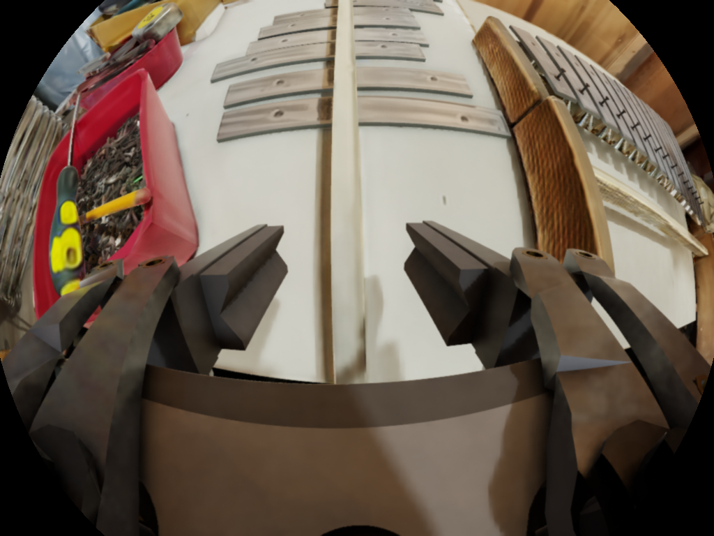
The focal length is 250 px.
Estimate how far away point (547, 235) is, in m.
0.148
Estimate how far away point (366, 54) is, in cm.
19.1
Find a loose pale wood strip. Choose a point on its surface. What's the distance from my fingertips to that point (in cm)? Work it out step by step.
Where the fingertips would meet: at (345, 245), depth ≈ 11.0 cm
Loose pale wood strip: at (345, 61), depth ≈ 14.0 cm
Forward = object depth - fingertip depth = 14.0 - 11.0 = 3.0 cm
Right of the fingertips ≈ -0.3 cm
Down from the fingertips ≈ -13.8 cm
Straight-line distance = sqrt(forward^2 + right^2 + down^2) = sqrt(3.0^2 + (-0.3)^2 + (-13.8)^2) = 14.1 cm
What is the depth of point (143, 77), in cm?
10.8
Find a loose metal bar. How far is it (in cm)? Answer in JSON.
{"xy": [317, 14], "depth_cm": 20.6}
